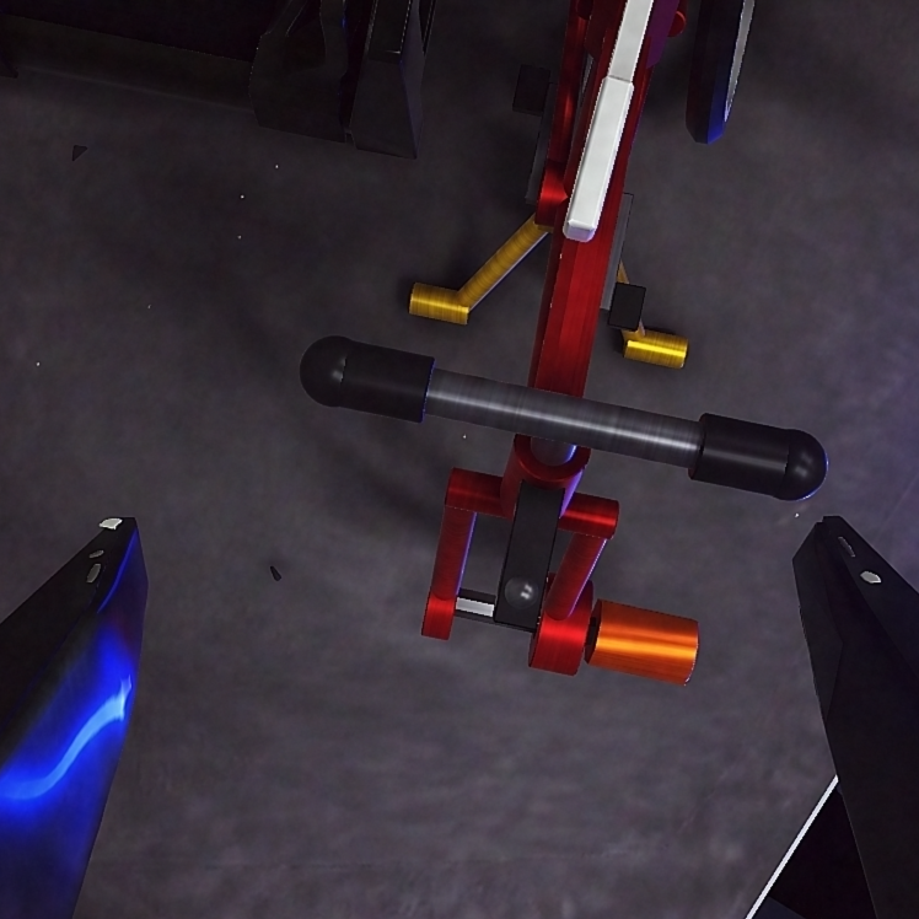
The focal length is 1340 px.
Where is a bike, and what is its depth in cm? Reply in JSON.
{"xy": [398, 385], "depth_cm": 19.1}
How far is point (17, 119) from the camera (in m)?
0.341
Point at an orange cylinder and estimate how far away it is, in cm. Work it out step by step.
Pixel: (665, 659)
Endpoints: (635, 674), (649, 609)
Size in pixels = sqrt((649 - 635)^2 + (674 - 609)^2) = 66 px
True size: about 1.4 cm
Distance from the camera = focal length * true size / size in pixels = 1340 * 1.4 / 66 = 28.4 cm
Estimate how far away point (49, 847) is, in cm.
12.7
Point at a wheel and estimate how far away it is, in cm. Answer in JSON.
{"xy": [710, 116], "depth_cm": 28.0}
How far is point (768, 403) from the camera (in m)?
0.341
